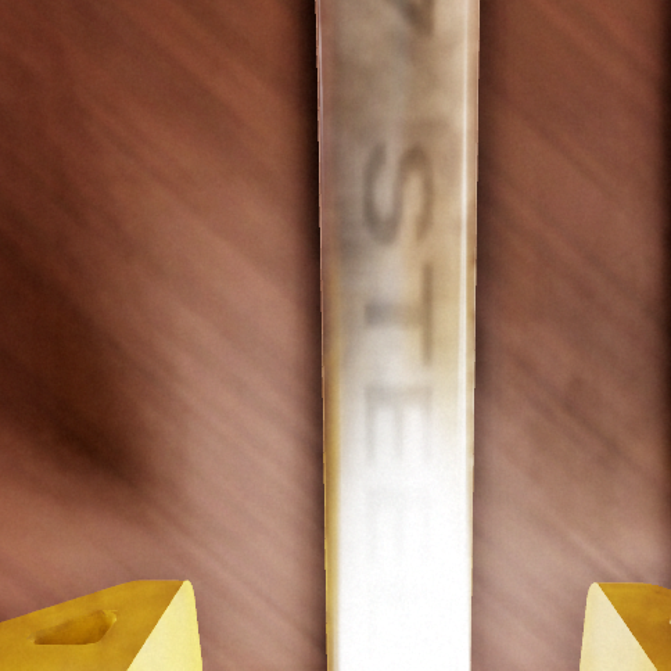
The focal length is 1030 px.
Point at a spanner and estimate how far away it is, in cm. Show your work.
Pixel: (399, 361)
Edge pixels: (320, 271), (475, 271)
Apparent size = 475 - 320 = 155 px
Actual size ≈ 1.4 cm
Distance from the camera = focal length · actual size / apparent size = 1030 · 1.4 / 155 = 9.3 cm
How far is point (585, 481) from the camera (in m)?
0.100
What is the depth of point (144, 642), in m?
0.075
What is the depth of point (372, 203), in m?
0.089
